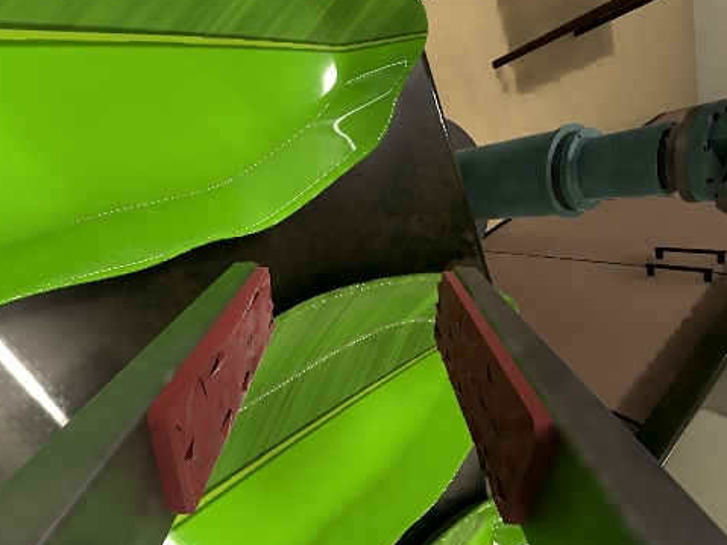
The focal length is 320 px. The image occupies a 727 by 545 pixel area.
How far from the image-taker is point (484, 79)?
1.324 m

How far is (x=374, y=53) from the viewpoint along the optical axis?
0.146m

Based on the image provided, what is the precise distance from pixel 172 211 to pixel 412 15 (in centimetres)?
13.4

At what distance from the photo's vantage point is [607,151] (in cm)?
47.8

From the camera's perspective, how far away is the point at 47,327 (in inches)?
4.41

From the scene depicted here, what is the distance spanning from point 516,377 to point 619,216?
134.1cm

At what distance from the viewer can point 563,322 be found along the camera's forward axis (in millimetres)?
751

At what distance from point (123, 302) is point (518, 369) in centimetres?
13.8

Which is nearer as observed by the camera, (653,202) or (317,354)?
(317,354)

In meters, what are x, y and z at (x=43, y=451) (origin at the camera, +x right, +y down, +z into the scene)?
(-0.028, 0.016, 0.028)

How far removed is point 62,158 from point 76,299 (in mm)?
50

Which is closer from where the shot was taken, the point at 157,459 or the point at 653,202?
the point at 157,459

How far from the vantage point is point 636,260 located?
0.851 m

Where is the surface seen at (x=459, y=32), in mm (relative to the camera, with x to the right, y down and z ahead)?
(366, -928, 1227)

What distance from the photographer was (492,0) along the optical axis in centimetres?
128.8

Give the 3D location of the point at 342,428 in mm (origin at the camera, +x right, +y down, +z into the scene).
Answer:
(-12, 83, 176)

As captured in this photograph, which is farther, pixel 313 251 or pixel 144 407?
pixel 313 251

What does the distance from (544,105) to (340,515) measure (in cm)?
184.9

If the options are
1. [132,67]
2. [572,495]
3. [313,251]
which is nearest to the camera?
[572,495]

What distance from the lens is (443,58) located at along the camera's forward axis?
120.8 cm

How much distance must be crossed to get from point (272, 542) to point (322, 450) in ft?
0.158

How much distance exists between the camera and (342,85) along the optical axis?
0.148 m

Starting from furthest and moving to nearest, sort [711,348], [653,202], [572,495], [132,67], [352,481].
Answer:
[653,202] > [711,348] > [352,481] > [132,67] > [572,495]
